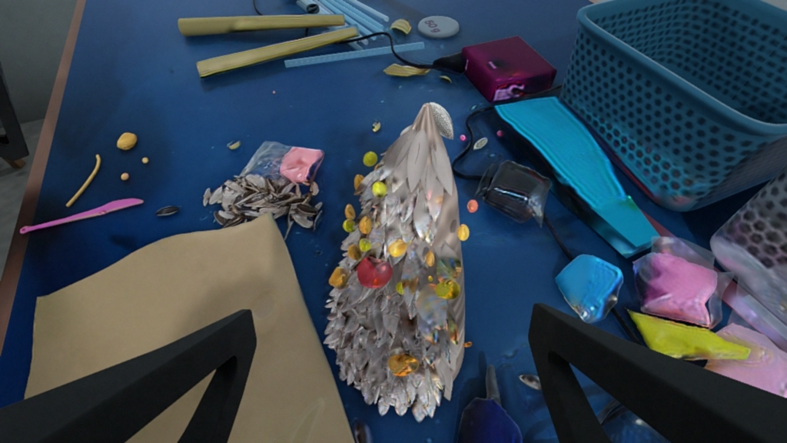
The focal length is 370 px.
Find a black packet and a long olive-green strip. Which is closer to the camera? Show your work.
Black packet: pixel (517, 181), depth: about 34.9 cm
Long olive-green strip: pixel (211, 65), depth: about 49.8 cm
Comparison: 34.9 < 49.8
Closer: black packet
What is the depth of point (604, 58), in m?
0.361
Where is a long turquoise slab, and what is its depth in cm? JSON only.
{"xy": [566, 169], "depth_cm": 36.6}
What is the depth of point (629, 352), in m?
0.075
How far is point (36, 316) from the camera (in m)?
0.297
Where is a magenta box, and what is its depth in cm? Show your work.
Position in the image: (524, 66)
Edges: (467, 77), (547, 61)
Size in pixels = sqrt((547 - 467)^2 + (77 - 61)^2) = 82 px
True size: about 9.9 cm
Distance from the camera = focal length * true size / size in pixels = 370 * 9.9 / 82 = 44.7 cm
